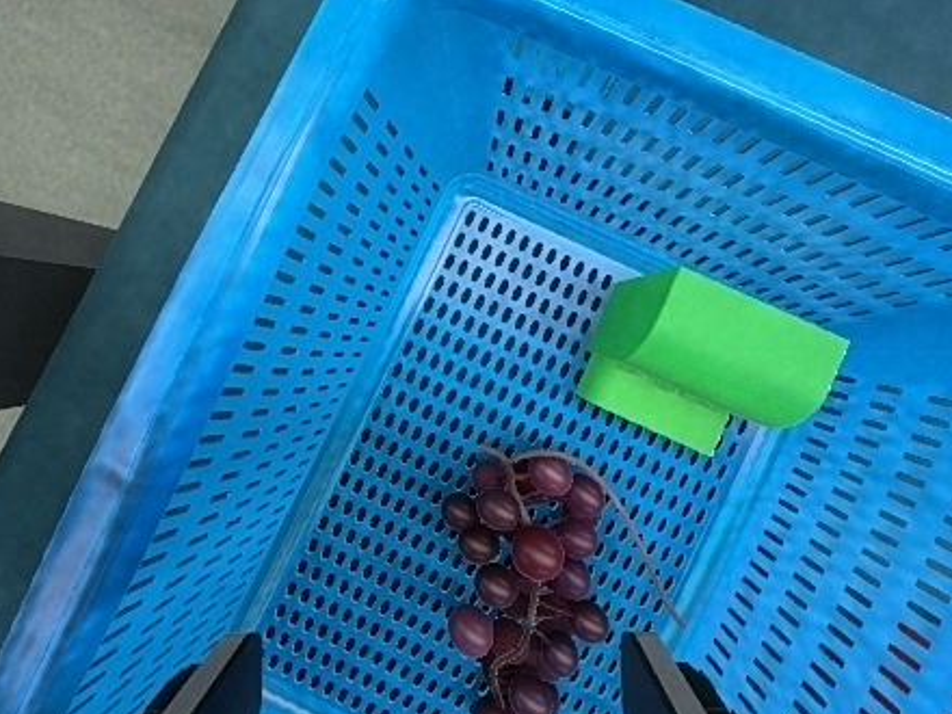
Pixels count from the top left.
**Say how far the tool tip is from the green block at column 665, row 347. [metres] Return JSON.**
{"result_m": 0.110}

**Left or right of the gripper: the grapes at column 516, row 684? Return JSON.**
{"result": "right"}

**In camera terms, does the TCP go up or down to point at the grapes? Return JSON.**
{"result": "down"}

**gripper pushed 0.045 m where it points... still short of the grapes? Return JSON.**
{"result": true}

